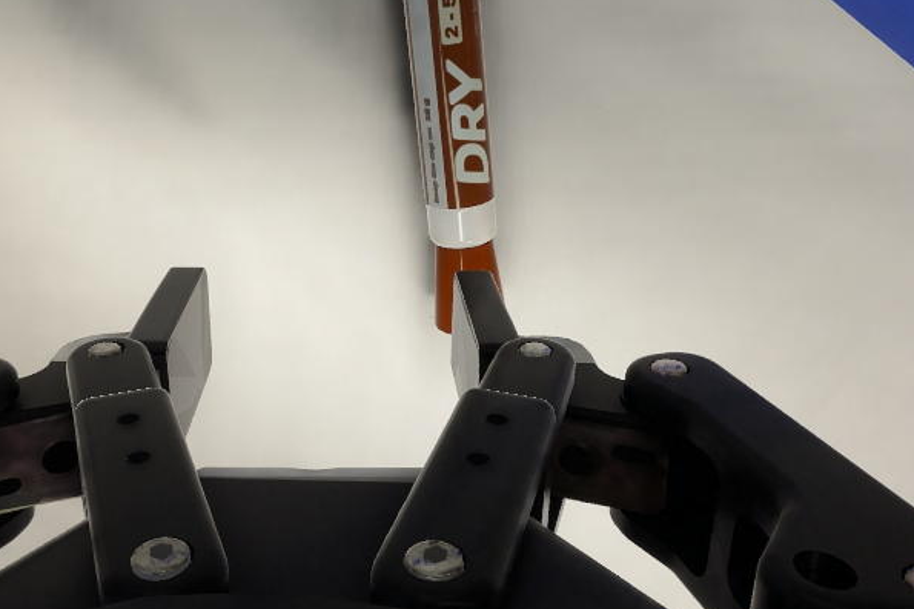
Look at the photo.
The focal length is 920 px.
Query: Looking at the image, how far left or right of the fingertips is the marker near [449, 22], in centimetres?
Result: right 2.5 centimetres
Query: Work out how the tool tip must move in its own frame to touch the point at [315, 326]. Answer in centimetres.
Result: left 0.7 centimetres, down 3.1 centimetres, forward 6.1 centimetres
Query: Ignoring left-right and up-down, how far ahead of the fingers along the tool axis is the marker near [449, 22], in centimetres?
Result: 4.0 centimetres
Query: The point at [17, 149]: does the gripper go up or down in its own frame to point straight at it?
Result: up
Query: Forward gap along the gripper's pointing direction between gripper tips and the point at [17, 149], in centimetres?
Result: 6.0 centimetres
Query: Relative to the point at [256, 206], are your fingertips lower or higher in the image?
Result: lower
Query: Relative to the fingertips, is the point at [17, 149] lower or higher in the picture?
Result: higher
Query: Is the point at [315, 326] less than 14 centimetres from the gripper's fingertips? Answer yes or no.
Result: yes
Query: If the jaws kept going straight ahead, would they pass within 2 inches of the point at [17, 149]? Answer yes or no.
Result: no
